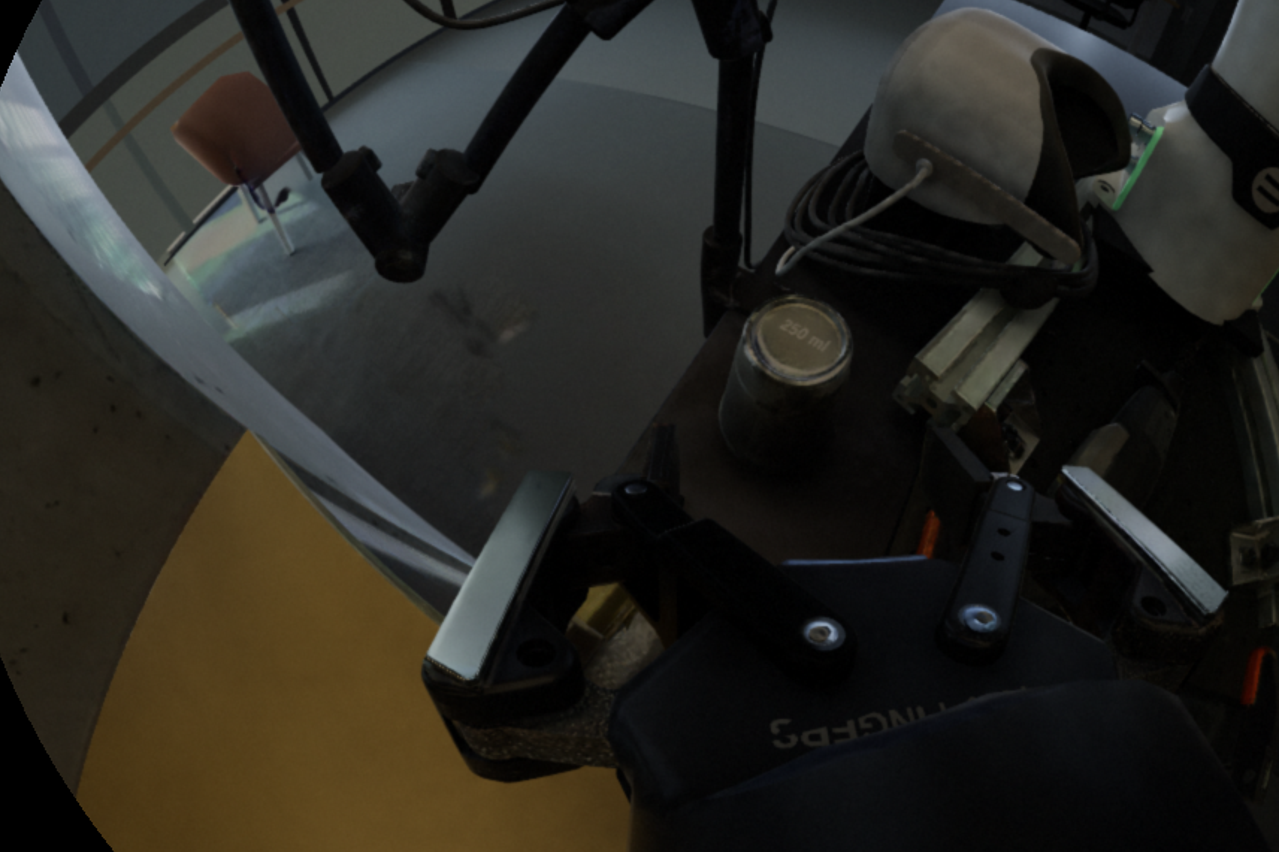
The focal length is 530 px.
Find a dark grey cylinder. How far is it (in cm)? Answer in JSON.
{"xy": [1116, 446], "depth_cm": 21.9}
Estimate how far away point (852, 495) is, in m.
0.260
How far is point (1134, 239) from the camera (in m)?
0.279
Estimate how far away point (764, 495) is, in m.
0.261
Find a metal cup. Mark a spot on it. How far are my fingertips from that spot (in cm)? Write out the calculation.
Where the fingertips would meet: at (801, 440), depth ≈ 16.9 cm
Metal cup: at (789, 369), depth ≈ 21.6 cm
Forward = object depth - fingertip depth = 21.6 - 16.9 = 4.7 cm
Right of the fingertips ≈ 0.3 cm
Down from the fingertips ≈ -2.3 cm
Distance = sqrt(forward^2 + right^2 + down^2) = sqrt(4.7^2 + 0.3^2 + (-2.3)^2) = 5.2 cm
